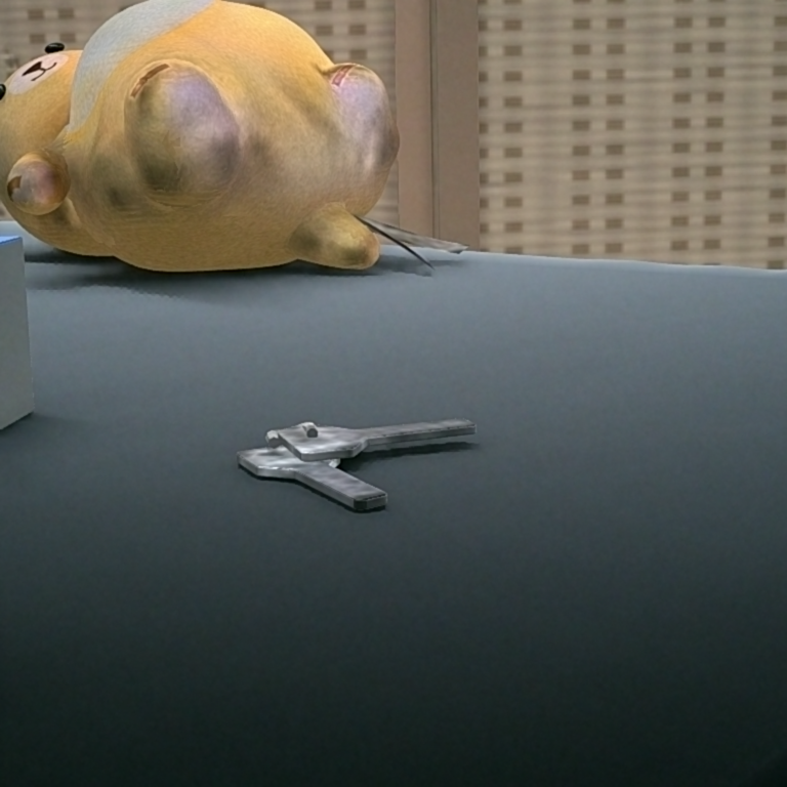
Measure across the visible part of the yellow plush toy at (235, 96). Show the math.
True size ~ 10.4 cm
Edge pixels: (235, 3), (235, 269)
Size in the image = 269 - 3 = 266 px
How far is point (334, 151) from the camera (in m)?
0.597
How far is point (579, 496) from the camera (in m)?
0.277
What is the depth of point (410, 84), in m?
1.041
